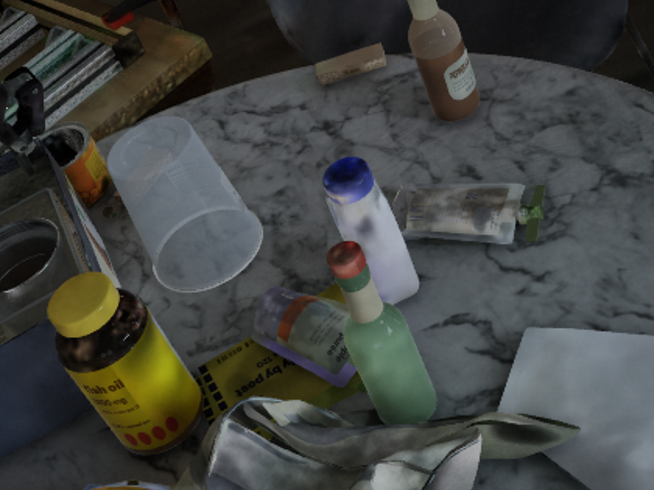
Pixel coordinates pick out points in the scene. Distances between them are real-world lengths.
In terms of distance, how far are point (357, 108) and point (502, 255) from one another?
29.1 centimetres

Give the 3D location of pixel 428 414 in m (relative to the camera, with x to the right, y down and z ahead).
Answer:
(0.079, 0.132, 0.927)

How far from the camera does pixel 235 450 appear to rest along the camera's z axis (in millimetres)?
889

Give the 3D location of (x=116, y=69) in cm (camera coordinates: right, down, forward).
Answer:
(-27.1, -22.6, 151.7)

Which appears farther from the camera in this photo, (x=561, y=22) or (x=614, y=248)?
(x=561, y=22)

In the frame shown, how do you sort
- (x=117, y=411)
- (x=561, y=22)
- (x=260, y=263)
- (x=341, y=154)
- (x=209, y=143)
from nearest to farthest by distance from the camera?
1. (x=117, y=411)
2. (x=260, y=263)
3. (x=341, y=154)
4. (x=209, y=143)
5. (x=561, y=22)

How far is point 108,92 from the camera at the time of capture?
1497 millimetres

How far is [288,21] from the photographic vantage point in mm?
1690

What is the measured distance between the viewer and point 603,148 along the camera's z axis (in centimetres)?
108.0

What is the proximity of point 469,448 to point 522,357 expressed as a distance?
11.6cm

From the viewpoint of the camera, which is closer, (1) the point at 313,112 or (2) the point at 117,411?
(2) the point at 117,411

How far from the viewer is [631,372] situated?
2.892 feet

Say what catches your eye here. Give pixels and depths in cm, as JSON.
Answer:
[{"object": "green bottle", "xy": [386, 358], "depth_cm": 87.0}, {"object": "packet", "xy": [458, 203], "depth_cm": 105.7}, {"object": "yellow lidded supplement jar", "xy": [145, 386], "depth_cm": 94.8}, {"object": "wooden block", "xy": [365, 58], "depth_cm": 127.7}, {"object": "hot sauce bottle", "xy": [447, 64], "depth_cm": 112.5}, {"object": "translucent plastic container", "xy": [212, 218], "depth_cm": 109.0}]

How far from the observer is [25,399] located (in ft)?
3.372

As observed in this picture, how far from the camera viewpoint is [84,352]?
91.8 centimetres

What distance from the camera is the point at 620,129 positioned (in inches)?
42.88

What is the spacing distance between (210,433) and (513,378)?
23.6cm

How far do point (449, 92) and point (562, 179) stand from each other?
15.0 centimetres
